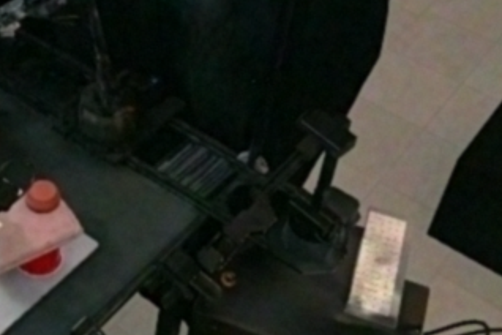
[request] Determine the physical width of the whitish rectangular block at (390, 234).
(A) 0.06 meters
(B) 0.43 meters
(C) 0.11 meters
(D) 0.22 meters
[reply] (C)
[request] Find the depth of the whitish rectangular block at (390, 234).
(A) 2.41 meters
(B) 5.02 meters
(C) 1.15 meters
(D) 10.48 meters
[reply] (A)
